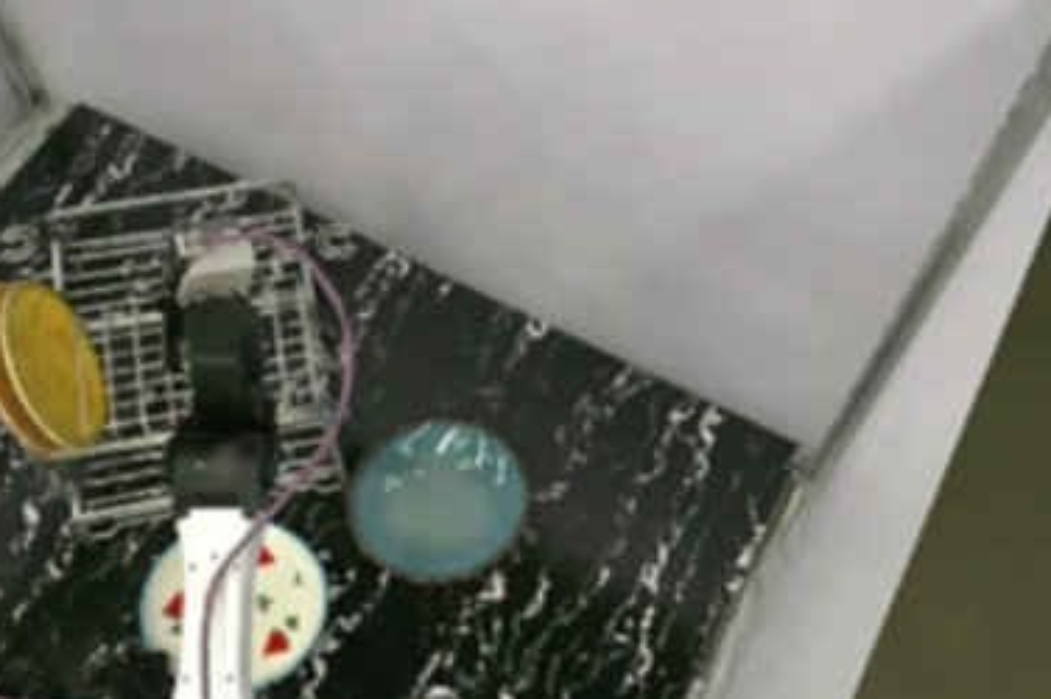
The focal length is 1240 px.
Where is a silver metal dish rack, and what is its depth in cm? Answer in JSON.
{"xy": [71, 490], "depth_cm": 140.8}
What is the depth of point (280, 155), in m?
1.629
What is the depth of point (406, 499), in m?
1.509
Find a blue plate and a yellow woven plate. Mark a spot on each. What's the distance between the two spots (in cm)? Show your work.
Blue plate: pixel (417, 482), depth ≈ 152.0 cm
Yellow woven plate: pixel (40, 345), depth ≈ 128.8 cm
Offset across the image ≈ 37.9 cm
Depth offset = 152.0 − 128.8 = 23.2 cm
Distance = √(offset across the image² + depth offset²) = √(37.9² + 23.2²) = 44.4 cm
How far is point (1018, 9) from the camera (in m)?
0.938
